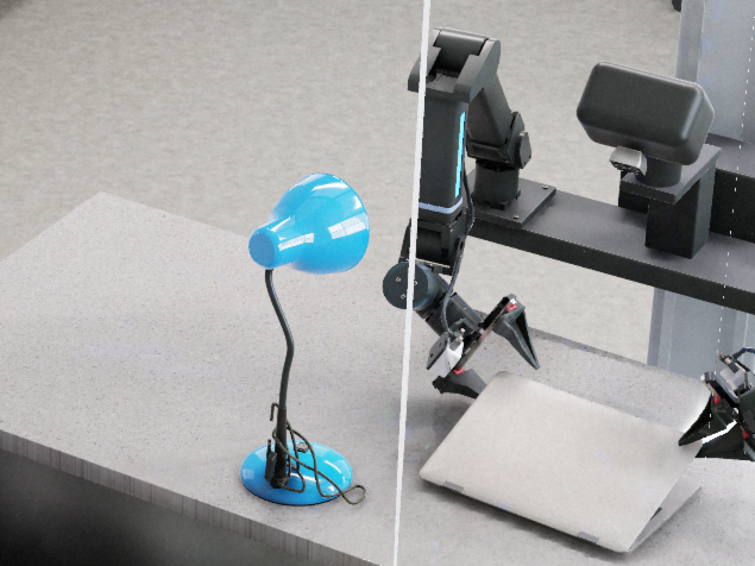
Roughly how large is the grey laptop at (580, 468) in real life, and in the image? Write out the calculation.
Actual size ≈ 31.2 cm
Edge pixels: (454, 425), (683, 504)
Size in the image = √((683 - 454)² + (504 - 425)²) = 242 px
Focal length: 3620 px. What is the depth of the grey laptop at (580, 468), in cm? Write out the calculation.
Depth = focal length · actual size / size in the image = 3620 · 31.2 / 242 = 466.7 cm
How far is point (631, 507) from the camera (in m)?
4.525
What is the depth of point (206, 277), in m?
5.086
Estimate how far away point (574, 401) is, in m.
4.669
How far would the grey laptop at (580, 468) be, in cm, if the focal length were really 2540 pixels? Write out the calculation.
Depth = focal length · actual size / size in the image = 2540 · 31.2 / 242 = 327.5 cm
